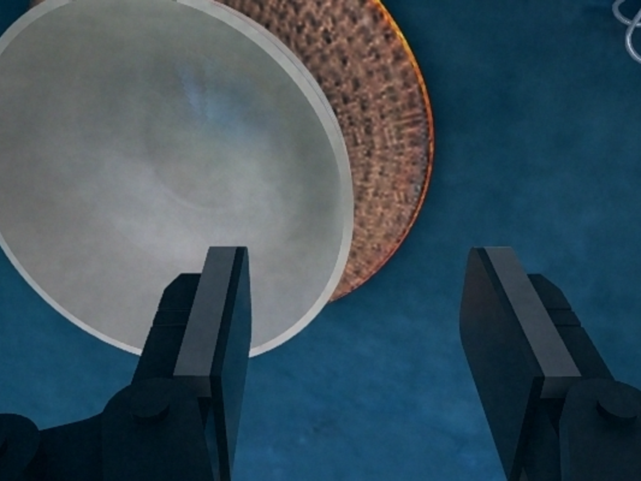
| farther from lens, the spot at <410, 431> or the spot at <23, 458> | The spot at <410, 431> |
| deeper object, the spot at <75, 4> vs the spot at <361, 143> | The spot at <361, 143> |
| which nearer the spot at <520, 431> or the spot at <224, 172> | The spot at <520, 431> |
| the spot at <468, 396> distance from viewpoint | 27.5 cm |
